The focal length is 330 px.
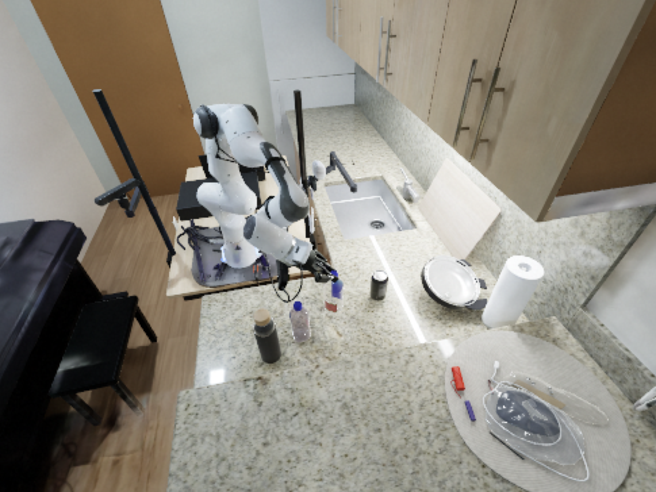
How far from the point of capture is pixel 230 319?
128.0 cm

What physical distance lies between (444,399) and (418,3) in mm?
1218

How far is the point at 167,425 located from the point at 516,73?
2155 millimetres

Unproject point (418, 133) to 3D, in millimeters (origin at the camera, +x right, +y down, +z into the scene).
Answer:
(516, -643, 1909)

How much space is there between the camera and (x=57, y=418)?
1.84m

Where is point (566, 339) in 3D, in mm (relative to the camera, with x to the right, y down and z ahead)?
(745, 295, 1054)

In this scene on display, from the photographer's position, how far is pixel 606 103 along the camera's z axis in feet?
1.87

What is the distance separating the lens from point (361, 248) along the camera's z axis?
5.175ft

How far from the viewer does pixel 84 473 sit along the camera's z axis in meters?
1.63

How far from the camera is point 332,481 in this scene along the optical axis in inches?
30.71

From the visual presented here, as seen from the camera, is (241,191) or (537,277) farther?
(241,191)

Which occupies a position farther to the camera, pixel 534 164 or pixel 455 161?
pixel 455 161

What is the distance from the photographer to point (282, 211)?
0.94 m

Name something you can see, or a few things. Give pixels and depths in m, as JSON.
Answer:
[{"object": "round placemat", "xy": [479, 361], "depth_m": 0.999}, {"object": "cupboard door", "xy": [424, 50], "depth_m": 1.093}, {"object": "paper towel roll", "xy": [501, 315], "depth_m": 1.155}, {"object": "clear plastic bag", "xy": [533, 431], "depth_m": 0.826}, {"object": "cutting board", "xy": [456, 202], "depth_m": 1.533}, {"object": "cabinet door", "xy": [556, 83], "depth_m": 0.630}]

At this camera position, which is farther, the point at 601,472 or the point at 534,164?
the point at 601,472

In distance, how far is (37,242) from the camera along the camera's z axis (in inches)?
73.61

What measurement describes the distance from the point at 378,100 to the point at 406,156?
63.7cm

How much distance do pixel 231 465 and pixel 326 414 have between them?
26.1 cm
